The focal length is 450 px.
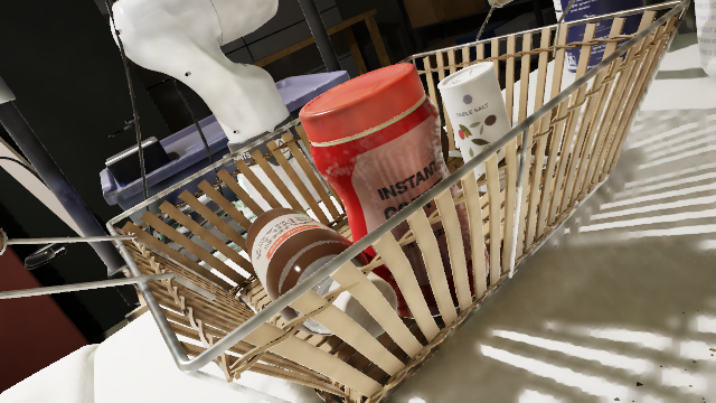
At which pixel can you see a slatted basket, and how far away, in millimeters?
[194, 300], 234 millimeters

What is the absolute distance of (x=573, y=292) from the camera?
0.765 feet

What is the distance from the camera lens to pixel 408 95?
0.680 ft

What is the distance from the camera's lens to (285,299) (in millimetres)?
143

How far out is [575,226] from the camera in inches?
11.03

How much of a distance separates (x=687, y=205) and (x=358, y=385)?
0.694ft

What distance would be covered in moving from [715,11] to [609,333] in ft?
0.995

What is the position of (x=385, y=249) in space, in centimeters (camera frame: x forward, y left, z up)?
(16.7, -1.0, -1.8)

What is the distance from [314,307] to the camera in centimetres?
15.7

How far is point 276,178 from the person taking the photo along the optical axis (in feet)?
1.288

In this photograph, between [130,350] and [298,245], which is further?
[130,350]

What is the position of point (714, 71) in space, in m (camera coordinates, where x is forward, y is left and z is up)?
(0.376, -0.296, 0.108)

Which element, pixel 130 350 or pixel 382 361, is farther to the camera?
pixel 130 350

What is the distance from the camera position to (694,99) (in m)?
0.367

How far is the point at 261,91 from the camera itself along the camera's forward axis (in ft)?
2.280

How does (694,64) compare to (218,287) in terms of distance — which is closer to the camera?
(218,287)

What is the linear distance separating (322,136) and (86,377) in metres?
0.301

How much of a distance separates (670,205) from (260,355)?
248 mm
